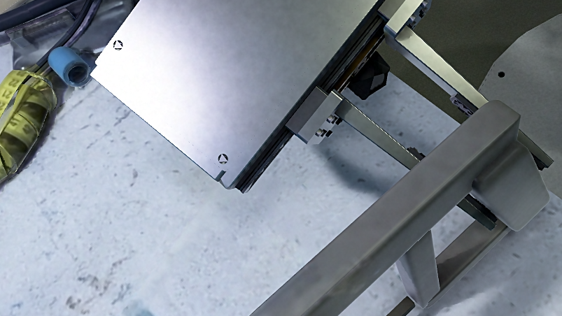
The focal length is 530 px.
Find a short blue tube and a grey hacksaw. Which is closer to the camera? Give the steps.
Short blue tube: pixel (73, 70), depth ≈ 42.7 cm
Grey hacksaw: pixel (369, 240), depth ≈ 17.4 cm
Comparison: 17.4 < 42.7
Closer to the camera: grey hacksaw
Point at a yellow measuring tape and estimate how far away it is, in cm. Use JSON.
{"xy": [26, 103], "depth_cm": 39.8}
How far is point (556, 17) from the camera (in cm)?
92.2
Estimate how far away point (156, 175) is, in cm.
37.2
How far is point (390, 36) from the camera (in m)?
0.232
